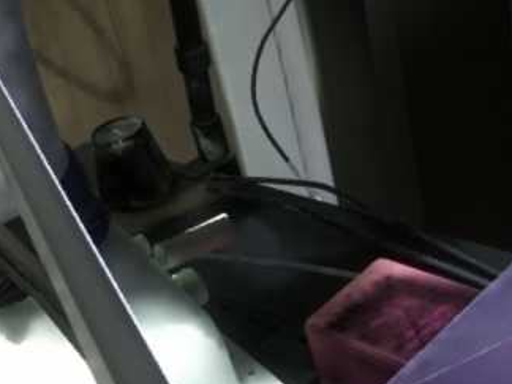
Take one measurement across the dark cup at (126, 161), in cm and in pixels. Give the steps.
Physical size ≈ 8.4 cm
Endpoints: (104, 121), (151, 206)
Apparent size = sqrt((151 - 104)^2 + (206 - 121)^2) = 97 px
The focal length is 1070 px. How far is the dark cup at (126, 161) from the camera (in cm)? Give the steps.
Distance = focal length * physical size / apparent size = 1070 * 8.4 / 97 = 92.7 cm
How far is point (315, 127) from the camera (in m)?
1.642
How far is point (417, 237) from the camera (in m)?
0.782
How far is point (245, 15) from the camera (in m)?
1.444
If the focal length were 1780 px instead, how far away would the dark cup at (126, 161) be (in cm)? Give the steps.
Distance = focal length * physical size / apparent size = 1780 * 8.4 / 97 = 154.1 cm
